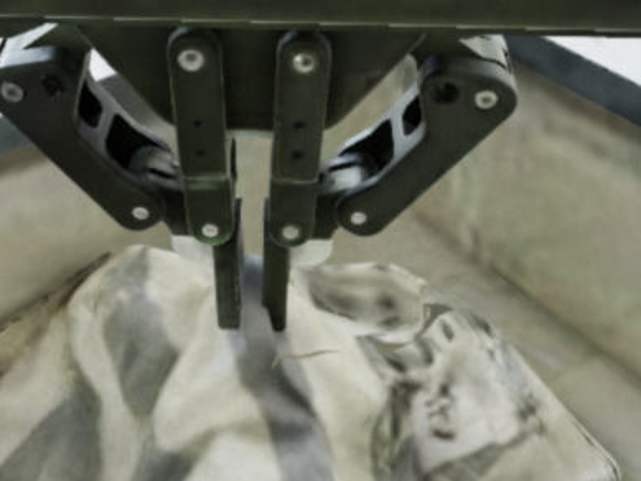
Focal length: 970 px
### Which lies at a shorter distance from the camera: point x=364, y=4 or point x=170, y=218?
point x=364, y=4

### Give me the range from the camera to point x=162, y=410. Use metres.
0.296 m

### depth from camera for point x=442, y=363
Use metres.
0.327 m

